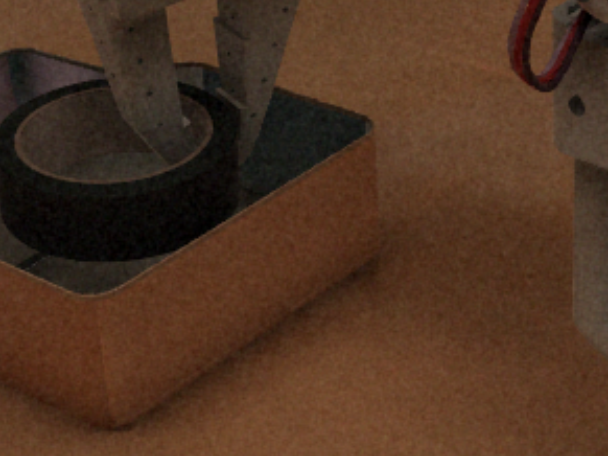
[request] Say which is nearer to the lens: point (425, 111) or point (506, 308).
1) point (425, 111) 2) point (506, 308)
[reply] 2
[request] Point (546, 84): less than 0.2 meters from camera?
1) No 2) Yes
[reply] 1
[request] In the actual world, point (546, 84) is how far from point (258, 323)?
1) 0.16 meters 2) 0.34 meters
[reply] 1
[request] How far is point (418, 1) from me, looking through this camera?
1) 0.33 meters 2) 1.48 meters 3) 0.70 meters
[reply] 3
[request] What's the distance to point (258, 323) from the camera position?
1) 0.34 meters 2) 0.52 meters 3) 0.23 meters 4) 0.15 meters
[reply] 2
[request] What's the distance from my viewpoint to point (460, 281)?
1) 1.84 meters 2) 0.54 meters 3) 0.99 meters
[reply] 2
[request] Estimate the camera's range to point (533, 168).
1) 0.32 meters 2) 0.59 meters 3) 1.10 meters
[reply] 2
